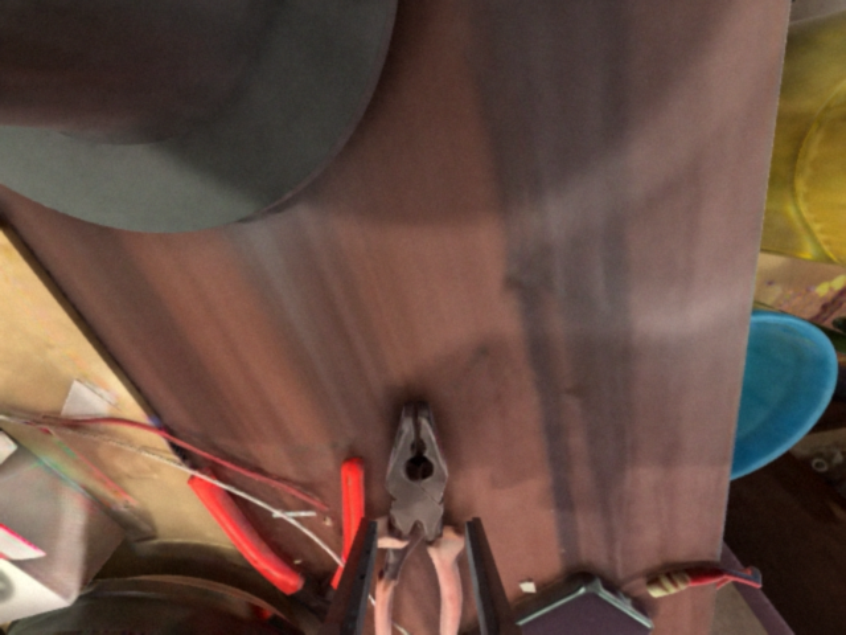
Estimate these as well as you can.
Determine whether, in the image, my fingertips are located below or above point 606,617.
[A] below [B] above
[B] above

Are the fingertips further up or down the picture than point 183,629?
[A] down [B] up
[B] up

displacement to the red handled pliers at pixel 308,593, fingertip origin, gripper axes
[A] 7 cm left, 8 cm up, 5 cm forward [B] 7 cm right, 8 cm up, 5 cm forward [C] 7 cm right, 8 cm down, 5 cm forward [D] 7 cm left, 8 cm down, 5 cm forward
[D] 7 cm left, 8 cm down, 5 cm forward

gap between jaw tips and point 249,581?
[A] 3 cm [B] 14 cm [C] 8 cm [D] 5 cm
[B] 14 cm

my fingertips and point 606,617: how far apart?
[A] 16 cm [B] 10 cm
[A] 16 cm

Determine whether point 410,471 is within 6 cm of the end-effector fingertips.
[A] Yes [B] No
[A] Yes

